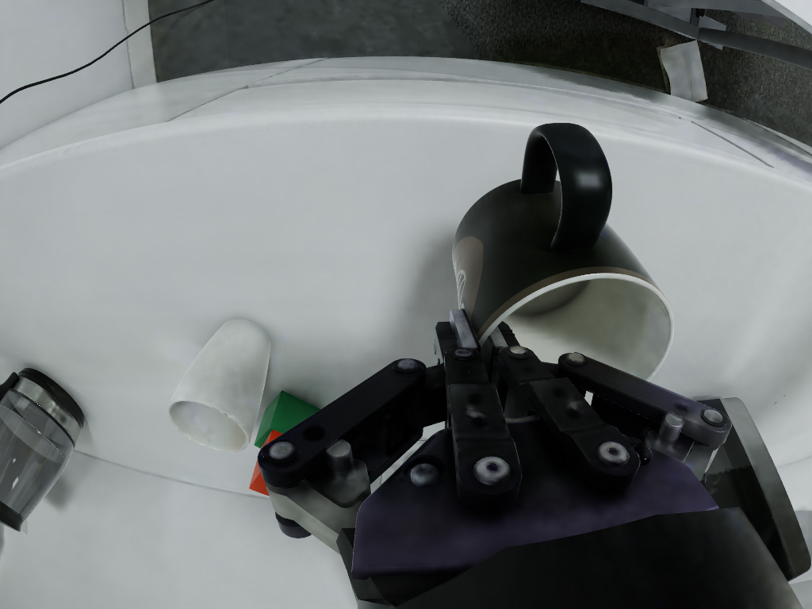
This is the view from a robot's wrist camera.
(1) Is the white cup leftwards compared to the claw?
Solution: yes
(2) Estimate how far from the lens the white cup is. Report lengths in mm. Number only.
Solution: 284
(3) From the camera's perspective on the wrist, up or down to point at the white cup?
Solution: down
